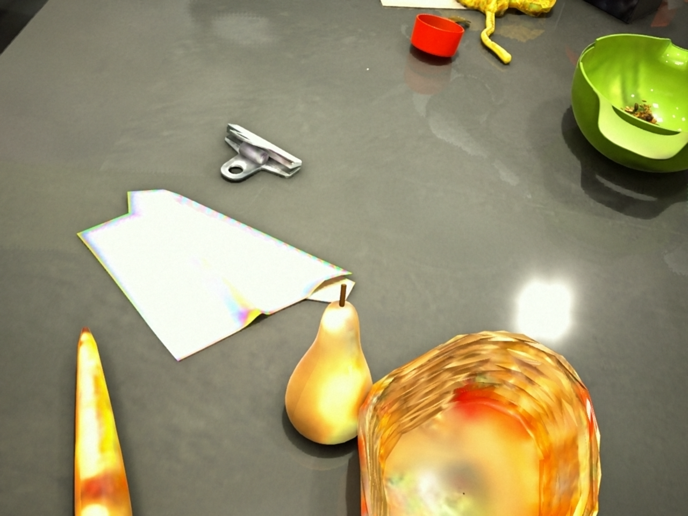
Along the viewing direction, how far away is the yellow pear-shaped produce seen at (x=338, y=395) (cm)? ~53.1 cm
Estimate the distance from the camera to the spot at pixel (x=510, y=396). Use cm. ~60.2 cm
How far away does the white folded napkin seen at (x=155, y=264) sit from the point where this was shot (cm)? ~65.8 cm
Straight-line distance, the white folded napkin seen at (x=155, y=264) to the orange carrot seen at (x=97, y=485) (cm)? ~22.5 cm
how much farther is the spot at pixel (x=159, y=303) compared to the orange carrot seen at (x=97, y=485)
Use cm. ~14.9 cm
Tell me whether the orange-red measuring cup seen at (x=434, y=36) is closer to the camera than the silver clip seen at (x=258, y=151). nope
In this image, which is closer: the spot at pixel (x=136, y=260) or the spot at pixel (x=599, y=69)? the spot at pixel (x=136, y=260)
